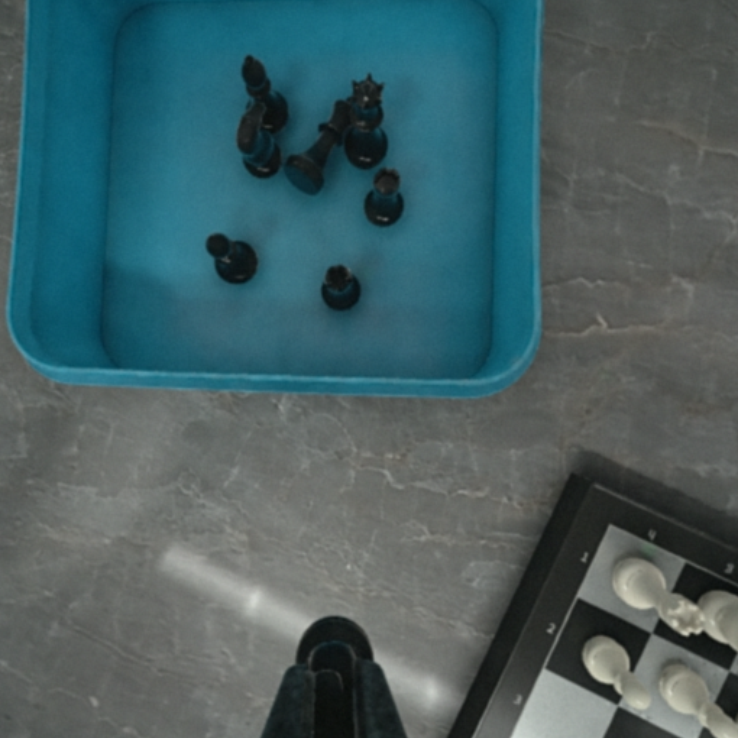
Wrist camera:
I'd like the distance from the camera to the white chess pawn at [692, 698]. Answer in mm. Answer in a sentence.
The white chess pawn at [692, 698] lies at roughly 164 millimeters from the camera.
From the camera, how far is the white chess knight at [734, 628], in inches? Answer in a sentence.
In camera coordinates, the white chess knight at [734, 628] has a depth of 6 inches.
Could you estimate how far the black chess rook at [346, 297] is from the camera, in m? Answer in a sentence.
Relative to the camera, the black chess rook at [346, 297] sits at a depth of 0.18 meters.
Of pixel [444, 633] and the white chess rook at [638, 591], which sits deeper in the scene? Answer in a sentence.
Of the two, pixel [444, 633] and the white chess rook at [638, 591], the farther is pixel [444, 633].
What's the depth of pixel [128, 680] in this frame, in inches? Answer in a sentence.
The z-distance from the camera to pixel [128, 680] is 7 inches.
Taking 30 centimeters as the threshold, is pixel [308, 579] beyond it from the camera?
no
